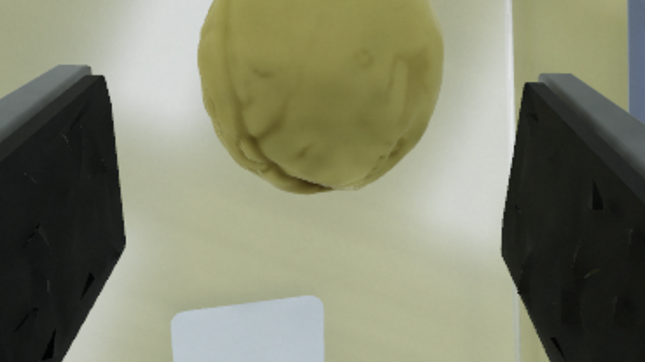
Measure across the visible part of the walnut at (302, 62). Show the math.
Actual span ≈ 3.5 cm
Edge pixels: (197, 62), (443, 62)
Span in pixels = 443 − 197 = 246 px
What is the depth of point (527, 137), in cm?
7.3
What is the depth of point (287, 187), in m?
0.096
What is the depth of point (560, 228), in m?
0.062
